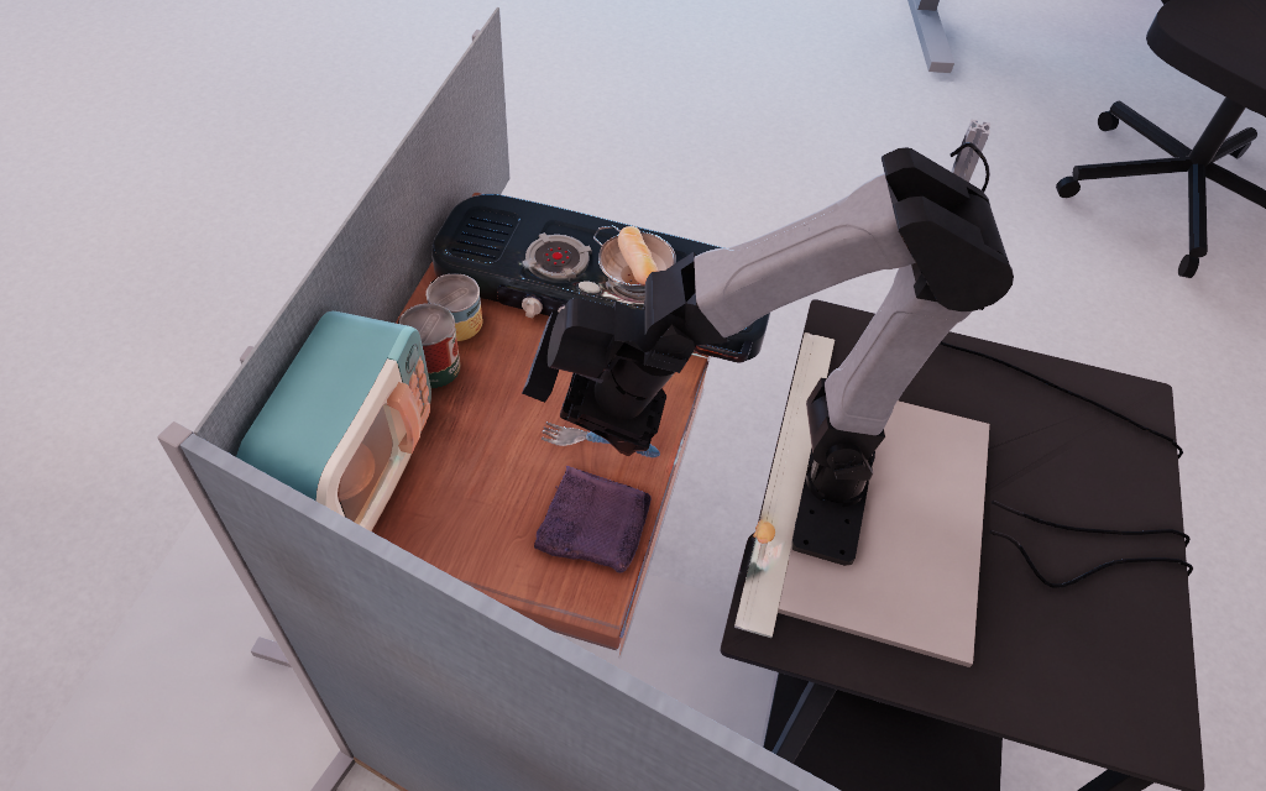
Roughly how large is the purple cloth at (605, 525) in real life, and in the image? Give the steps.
Real size: about 10.6 cm
Opposite edges: (549, 507), (640, 536)
Size in the image = sqrt((640 - 549)^2 + (536 - 507)^2) = 96 px
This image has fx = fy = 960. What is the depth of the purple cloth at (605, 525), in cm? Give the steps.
Distance from the camera = focal length * real size / size in the image = 960 * 10.6 / 96 = 106.0 cm
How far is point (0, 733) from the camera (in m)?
1.58
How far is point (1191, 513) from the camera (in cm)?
197.5
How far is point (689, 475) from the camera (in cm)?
196.7
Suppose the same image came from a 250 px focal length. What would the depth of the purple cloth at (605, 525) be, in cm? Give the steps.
Distance from the camera = focal length * real size / size in the image = 250 * 10.6 / 96 = 27.6 cm
